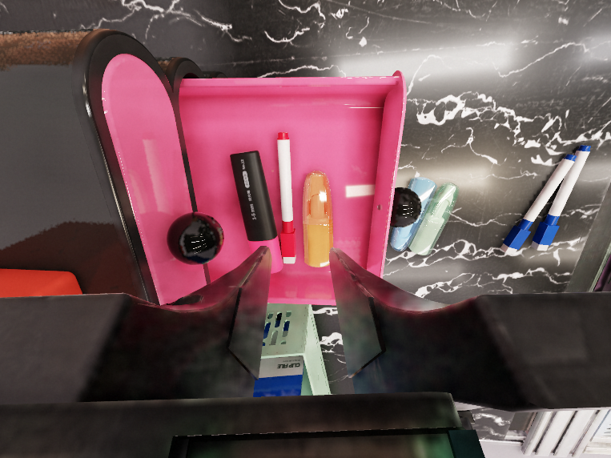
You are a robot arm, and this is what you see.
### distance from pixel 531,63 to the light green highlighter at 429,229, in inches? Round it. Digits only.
7

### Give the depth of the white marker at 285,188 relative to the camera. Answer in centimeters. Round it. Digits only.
21

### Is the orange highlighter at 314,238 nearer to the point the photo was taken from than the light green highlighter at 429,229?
Yes

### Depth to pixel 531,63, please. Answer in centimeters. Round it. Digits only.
23

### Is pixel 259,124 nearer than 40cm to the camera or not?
Yes

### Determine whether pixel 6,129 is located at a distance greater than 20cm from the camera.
No

